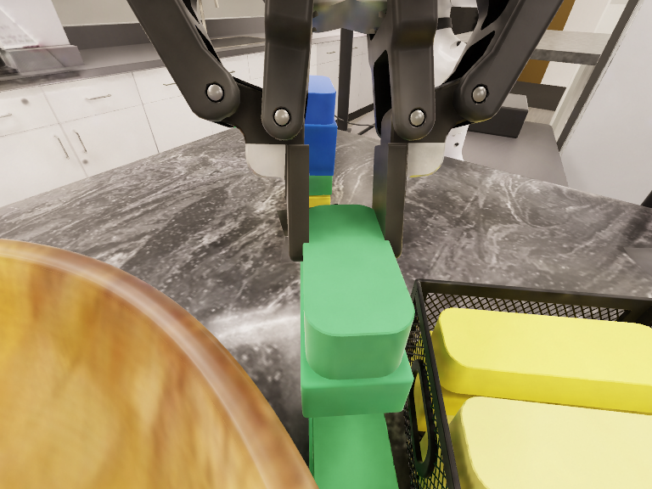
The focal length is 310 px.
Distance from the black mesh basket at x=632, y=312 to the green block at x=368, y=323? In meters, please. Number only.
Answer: 0.155
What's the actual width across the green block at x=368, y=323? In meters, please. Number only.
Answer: 0.029
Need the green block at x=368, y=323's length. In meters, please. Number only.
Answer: 0.070
